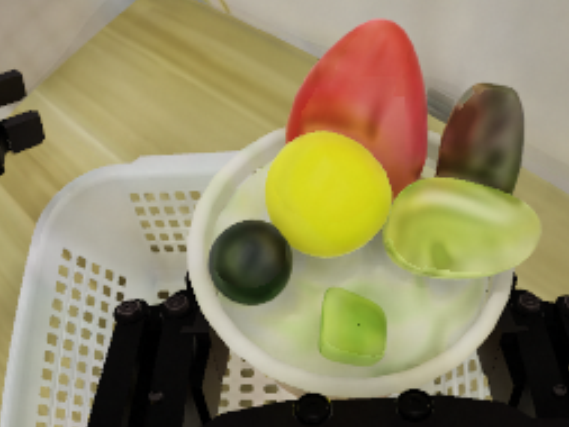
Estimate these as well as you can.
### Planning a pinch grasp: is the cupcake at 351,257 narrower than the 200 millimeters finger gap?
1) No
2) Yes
2

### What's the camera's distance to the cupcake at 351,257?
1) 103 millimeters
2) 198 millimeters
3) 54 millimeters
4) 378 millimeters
1

